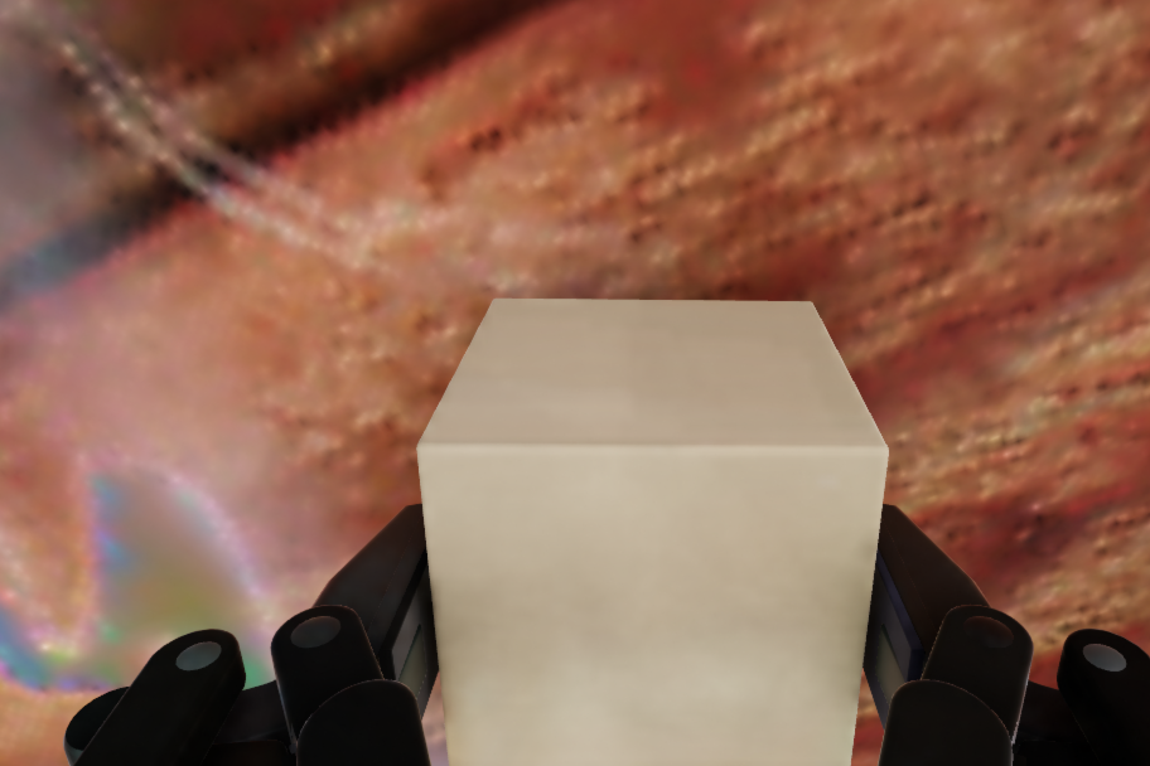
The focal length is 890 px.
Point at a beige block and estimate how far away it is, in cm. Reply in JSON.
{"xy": [575, 497], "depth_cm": 11.4}
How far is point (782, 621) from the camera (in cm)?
12.1
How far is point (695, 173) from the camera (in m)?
0.18
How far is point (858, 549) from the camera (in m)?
0.12
